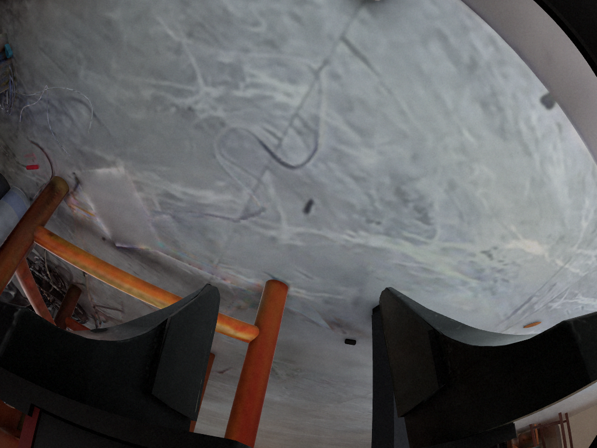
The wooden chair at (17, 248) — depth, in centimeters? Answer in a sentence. The camera depth at the wooden chair at (17, 248) is 26.5 cm.
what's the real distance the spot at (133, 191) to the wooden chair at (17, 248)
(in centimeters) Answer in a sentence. As the crow flies, the spot at (133, 191) to the wooden chair at (17, 248) is 18.7 cm.
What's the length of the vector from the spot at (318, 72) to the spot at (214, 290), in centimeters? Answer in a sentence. The actual distance between the spot at (318, 72) and the spot at (214, 290) is close to 20.5 cm.
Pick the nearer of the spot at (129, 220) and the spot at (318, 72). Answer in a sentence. When the spot at (129, 220) and the spot at (318, 72) are compared by distance to the camera, the closer is the spot at (318, 72).
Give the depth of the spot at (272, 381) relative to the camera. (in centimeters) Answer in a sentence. The camera depth at the spot at (272, 381) is 81.3 cm.
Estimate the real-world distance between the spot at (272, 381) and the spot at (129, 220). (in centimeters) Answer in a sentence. The actual distance between the spot at (272, 381) and the spot at (129, 220) is close to 65.7 cm.
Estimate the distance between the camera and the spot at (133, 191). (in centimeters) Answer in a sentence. The distance between the lens and the spot at (133, 191) is 36.0 cm.
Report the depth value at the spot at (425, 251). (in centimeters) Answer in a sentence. Relative to the camera, the spot at (425, 251) sits at a depth of 37.7 cm.
